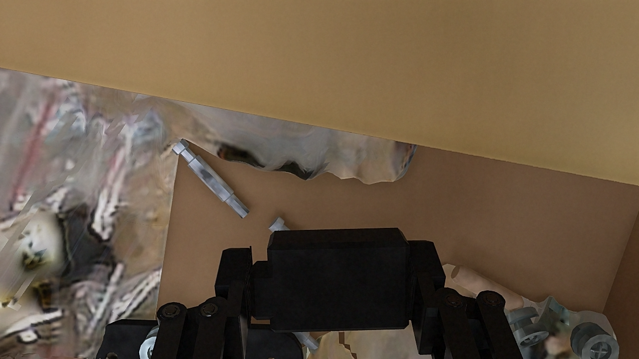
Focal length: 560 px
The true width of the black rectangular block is 3.1 cm.
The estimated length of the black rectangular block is 4.6 cm.
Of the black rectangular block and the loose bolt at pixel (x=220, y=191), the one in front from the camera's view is the black rectangular block.
